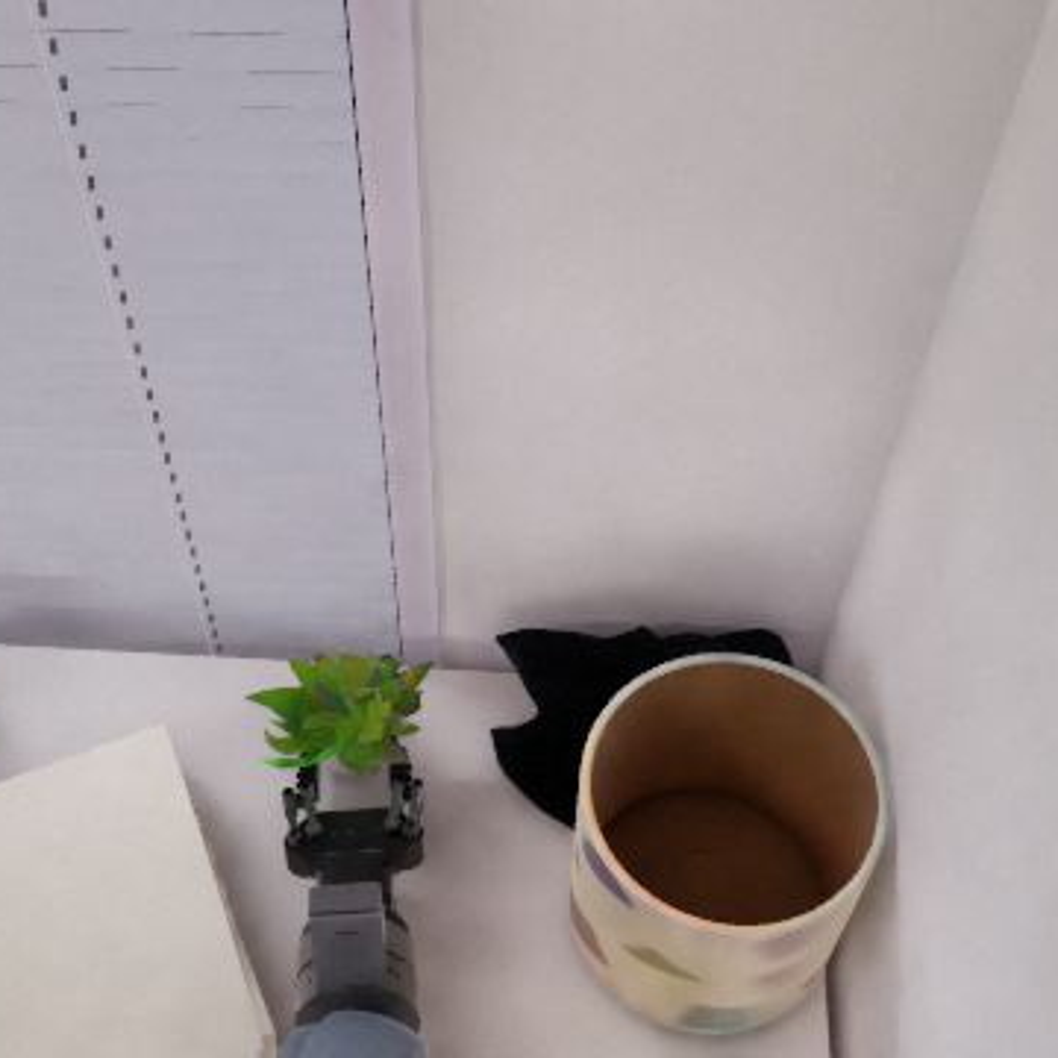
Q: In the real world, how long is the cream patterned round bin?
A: 9.8 inches
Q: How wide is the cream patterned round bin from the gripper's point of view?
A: 6.8 inches
